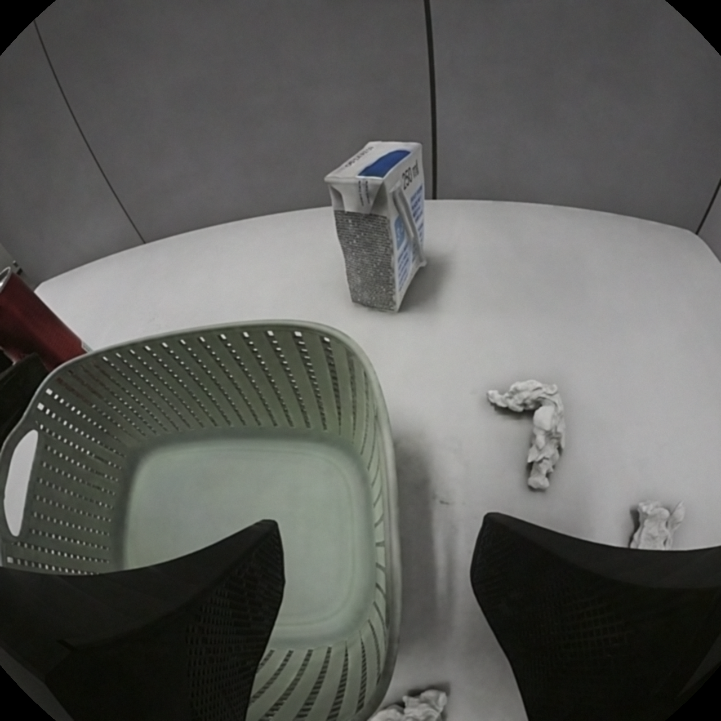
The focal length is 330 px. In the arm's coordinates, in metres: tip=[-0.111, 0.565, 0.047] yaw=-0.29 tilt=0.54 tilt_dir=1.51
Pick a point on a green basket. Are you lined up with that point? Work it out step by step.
Green basket: pixel (360, 614)
Where the gripper would land: (385, 550)
Offset right in the image ≈ -0.018 m
Offset up in the image ≈ -0.037 m
Image right, in the arm's axes = (cos(yaw), sin(yaw)) = (cos(-0.29), sin(-0.29)) = (0.958, -0.286)
Image up, in the arm's axes = (-sin(yaw), cos(yaw)) = (0.286, 0.958)
Move = offset right * image right + offset up * image up = -0.018 * (0.958, -0.286) + (-0.037) * (0.286, 0.958) = (-0.028, -0.030) m
Goal = tip + move = (-0.111, 0.565) + (-0.028, -0.030) = (-0.139, 0.535) m
Distance to move = sqrt((-0.028)^2 + (-0.030)^2) = 0.041 m
Lined up (within 0.02 m)? 0.041 >= 0.02, so no
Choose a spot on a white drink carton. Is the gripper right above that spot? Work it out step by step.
White drink carton: pixel (373, 206)
Where the gripper would land: (385, 550)
Offset right in the image ≈ 0.003 m
Offset up in the image ≈ 0.165 m
Image right, in the arm's axes = (cos(yaw), sin(yaw)) = (cos(-0.29), sin(-0.29)) = (0.958, -0.286)
Image up, in the arm's axes = (-sin(yaw), cos(yaw)) = (0.286, 0.958)
Move = offset right * image right + offset up * image up = 0.003 * (0.958, -0.286) + 0.165 * (0.286, 0.958) = (0.050, 0.157) m
Goal = tip + move = (-0.111, 0.565) + (0.050, 0.157) = (-0.061, 0.722) m
Distance to move = sqrt(0.050^2 + 0.157^2) = 0.165 m
Lined up (within 0.02 m)? 0.165 >= 0.02, so no
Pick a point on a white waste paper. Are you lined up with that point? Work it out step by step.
White waste paper: pixel (545, 395)
Where the gripper would land: (385, 550)
Offset right in the image ≈ 0.089 m
Offset up in the image ≈ 0.070 m
Image right, in the arm's axes = (cos(yaw), sin(yaw)) = (cos(-0.29), sin(-0.29)) = (0.958, -0.286)
Image up, in the arm's axes = (-sin(yaw), cos(yaw)) = (0.286, 0.958)
Move = offset right * image right + offset up * image up = 0.089 * (0.958, -0.286) + 0.070 * (0.286, 0.958) = (0.105, 0.042) m
Goal = tip + move = (-0.111, 0.565) + (0.105, 0.042) = (-0.006, 0.607) m
Distance to move = sqrt(0.105^2 + 0.042^2) = 0.113 m
Lined up (within 0.02 m)? 0.113 >= 0.02, so no
